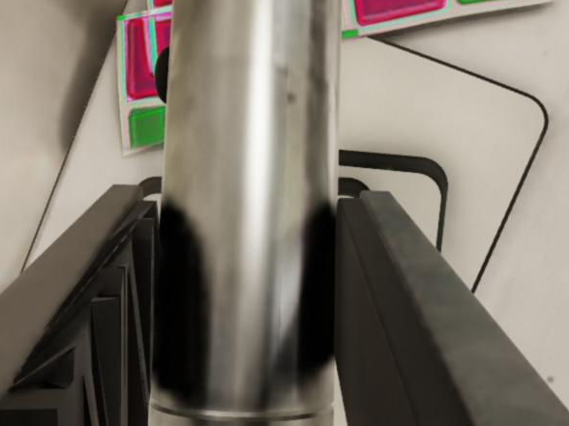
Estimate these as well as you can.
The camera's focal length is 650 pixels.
the wipe sachets seen at (132, 62) depth from viewpoint - 0.202m
the wipe sachets seen at (132, 62) to the surface at (344, 273) dist - 0.148m
camera depth of the surface at (509, 266) - 0.176m
the surface at (187, 63) distance from lens - 0.079m
